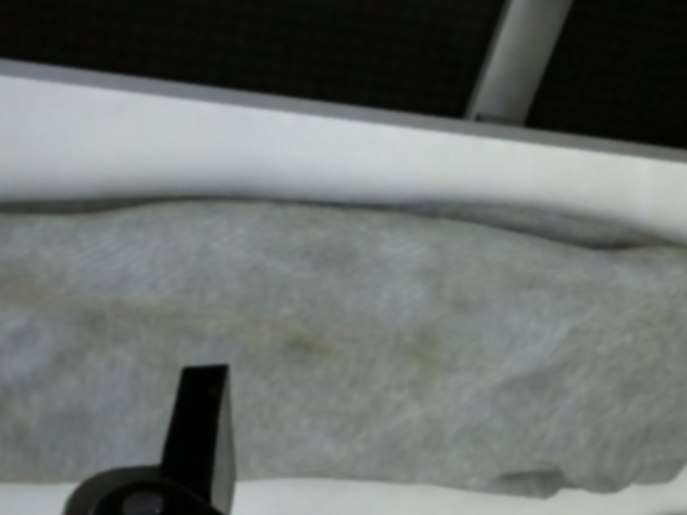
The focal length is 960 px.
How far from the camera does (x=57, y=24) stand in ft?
4.150

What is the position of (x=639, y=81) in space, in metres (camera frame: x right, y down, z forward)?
(0.464, -0.275, 1.505)

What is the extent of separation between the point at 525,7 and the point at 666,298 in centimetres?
80.7

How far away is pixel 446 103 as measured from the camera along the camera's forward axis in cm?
145.8

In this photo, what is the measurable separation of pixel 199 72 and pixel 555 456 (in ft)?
2.741

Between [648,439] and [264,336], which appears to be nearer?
[264,336]

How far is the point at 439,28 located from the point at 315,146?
0.883 metres

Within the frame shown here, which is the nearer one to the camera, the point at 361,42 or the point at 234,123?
the point at 234,123

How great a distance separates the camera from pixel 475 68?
143.2cm

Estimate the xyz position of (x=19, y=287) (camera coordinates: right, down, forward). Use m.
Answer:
(-0.174, 0.016, 0.518)

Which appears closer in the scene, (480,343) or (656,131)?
(480,343)

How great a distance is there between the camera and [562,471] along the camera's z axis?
71.5 centimetres

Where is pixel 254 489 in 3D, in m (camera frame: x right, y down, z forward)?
(-0.067, 0.173, 0.720)

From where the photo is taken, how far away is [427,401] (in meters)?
0.637

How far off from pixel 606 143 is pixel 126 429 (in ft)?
1.167

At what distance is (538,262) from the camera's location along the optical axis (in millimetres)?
579

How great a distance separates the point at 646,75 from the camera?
4.923ft

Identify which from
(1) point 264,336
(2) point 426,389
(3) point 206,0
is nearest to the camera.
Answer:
(1) point 264,336

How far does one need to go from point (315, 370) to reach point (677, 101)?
1.135 meters

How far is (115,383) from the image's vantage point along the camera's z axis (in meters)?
0.593

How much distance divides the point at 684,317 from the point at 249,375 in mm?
293

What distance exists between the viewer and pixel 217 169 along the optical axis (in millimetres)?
548

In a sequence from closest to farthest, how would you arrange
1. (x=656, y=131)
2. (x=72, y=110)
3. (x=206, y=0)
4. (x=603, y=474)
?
(x=72, y=110), (x=603, y=474), (x=206, y=0), (x=656, y=131)
